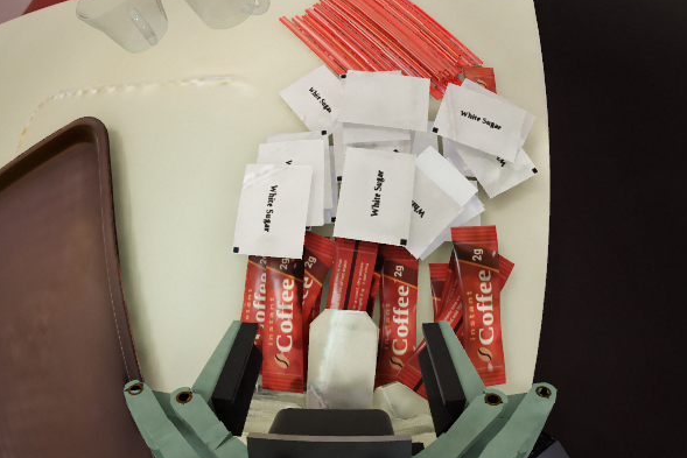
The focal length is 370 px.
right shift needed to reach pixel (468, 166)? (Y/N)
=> Y.
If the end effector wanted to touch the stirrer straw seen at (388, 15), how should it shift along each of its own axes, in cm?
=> 4.0 centimeters right; 18.2 centimeters up; 17.9 centimeters forward.
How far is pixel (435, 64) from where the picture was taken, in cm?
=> 26.5 centimeters.
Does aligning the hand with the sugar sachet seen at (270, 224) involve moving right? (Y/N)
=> N.
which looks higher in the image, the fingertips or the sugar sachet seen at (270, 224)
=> The sugar sachet seen at (270, 224).
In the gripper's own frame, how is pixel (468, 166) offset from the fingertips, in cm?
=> 8.2 centimeters right; 6.6 centimeters up; 8.0 centimeters forward.
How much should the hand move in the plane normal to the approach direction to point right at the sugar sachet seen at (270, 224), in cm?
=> 4.2 centimeters left; 3.5 centimeters up.
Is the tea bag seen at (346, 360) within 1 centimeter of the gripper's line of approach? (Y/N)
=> N.
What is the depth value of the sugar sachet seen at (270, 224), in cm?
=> 21.6 centimeters.
